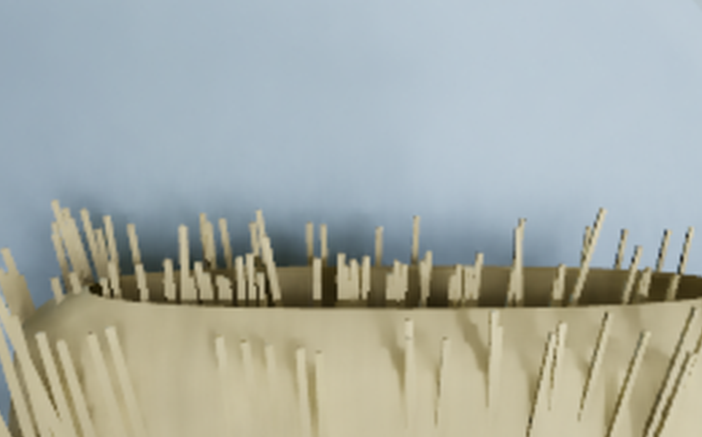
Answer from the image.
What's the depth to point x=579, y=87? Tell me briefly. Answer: 8.9 cm, roughly.
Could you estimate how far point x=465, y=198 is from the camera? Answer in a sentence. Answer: It's 9.3 cm away.
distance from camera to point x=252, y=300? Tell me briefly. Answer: Roughly 5.8 cm.
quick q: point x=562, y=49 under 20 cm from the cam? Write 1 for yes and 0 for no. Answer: 1
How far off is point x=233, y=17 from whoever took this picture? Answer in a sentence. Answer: Its depth is about 8.8 cm.
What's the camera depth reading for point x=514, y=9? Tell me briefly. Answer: About 8.7 cm.
